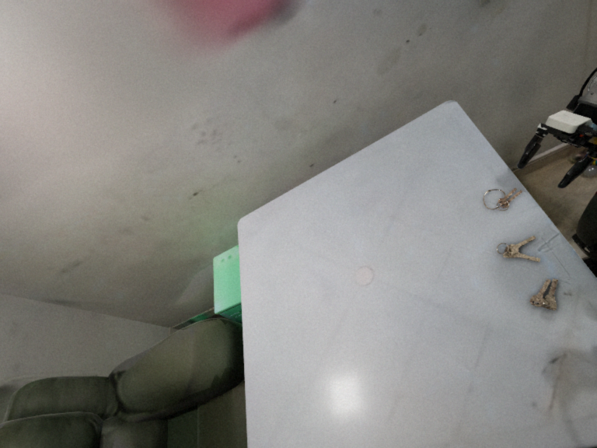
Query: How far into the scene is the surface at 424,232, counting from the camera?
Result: around 75.7 cm
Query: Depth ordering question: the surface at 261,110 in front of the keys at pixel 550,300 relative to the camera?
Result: no
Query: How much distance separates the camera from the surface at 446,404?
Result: around 59.0 cm
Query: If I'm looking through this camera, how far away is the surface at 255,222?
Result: around 109.5 cm
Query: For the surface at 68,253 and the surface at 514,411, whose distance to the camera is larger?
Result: the surface at 68,253
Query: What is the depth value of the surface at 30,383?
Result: around 122.4 cm
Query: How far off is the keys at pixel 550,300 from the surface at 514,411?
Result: around 20.2 cm
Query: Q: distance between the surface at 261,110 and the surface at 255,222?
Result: around 36.9 cm
